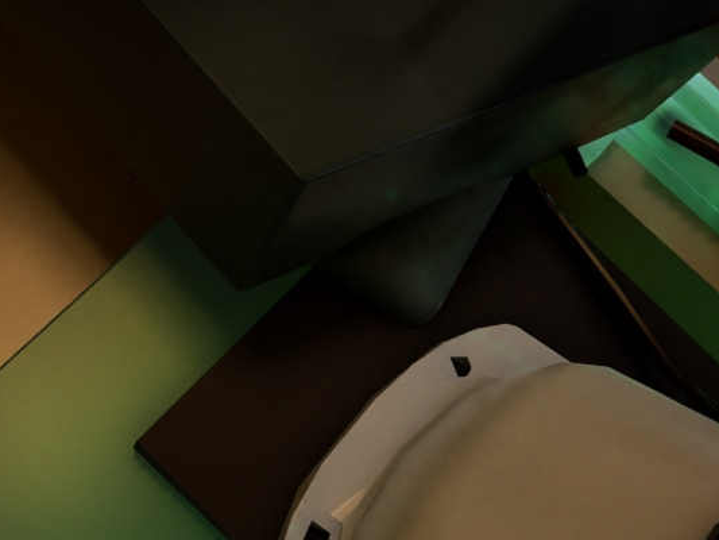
The point at (366, 343) — depth? [centimetres] Number only. Answer: 36
If I drew a straight line from the point at (553, 361) to the point at (428, 172), how long would it be? [centimetres] Number only. Answer: 10
Tell me the depth offset from the point at (428, 172) to the point at (553, 361). [centimetres] Number only. Answer: 6
Camera-wise, the point at (336, 355) or the point at (642, 470), which is closer? Answer: point at (642, 470)
What's the z-distance of the point at (472, 407) from the camera? [centimetres] Number only. Answer: 33
